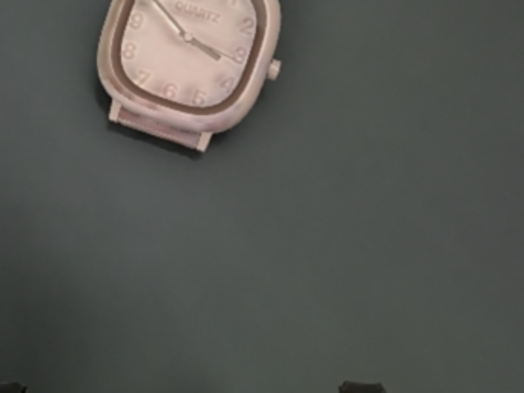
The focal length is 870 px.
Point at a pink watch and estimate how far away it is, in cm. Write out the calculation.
Pixel: (168, 69)
Edges: (104, 22), (280, 28)
Size in pixels = √((280 - 104)² + (28 - 22)²) = 176 px
Real size ≈ 3.5 cm
Distance from the camera = focal length × real size / size in pixels = 870 × 3.5 / 176 = 17.3 cm
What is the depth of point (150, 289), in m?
0.177
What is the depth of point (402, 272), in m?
0.179
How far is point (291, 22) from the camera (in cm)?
18.8
